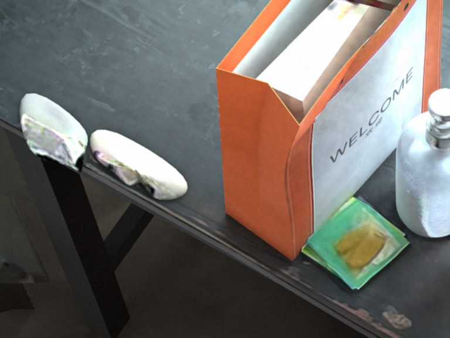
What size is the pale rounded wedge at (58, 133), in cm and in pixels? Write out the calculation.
Real span ≈ 8.1 cm
Opposite edges: (20, 120), (87, 143)
Apparent span = √((87 − 20)² + (143 − 120)²) = 71 px
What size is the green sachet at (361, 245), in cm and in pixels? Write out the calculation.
Real span ≈ 7.9 cm
Opposite edges: (331, 215), (383, 267)
Apparent span = √((383 − 331)² + (267 − 215)²) = 74 px
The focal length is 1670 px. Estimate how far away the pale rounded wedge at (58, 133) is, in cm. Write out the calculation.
Depth = focal length × real span / apparent span = 1670 × 8.1 / 71 = 190.5 cm
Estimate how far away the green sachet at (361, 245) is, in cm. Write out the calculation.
Depth = focal length × real span / apparent span = 1670 × 7.9 / 74 = 178.3 cm
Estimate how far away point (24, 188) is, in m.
2.704
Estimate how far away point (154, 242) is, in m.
2.639
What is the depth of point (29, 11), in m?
1.916
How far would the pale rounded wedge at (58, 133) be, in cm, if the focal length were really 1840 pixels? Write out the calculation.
Depth = focal length × real span / apparent span = 1840 × 8.1 / 71 = 209.9 cm
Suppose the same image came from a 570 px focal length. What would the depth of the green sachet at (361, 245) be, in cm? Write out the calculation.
Depth = focal length × real span / apparent span = 570 × 7.9 / 74 = 60.9 cm
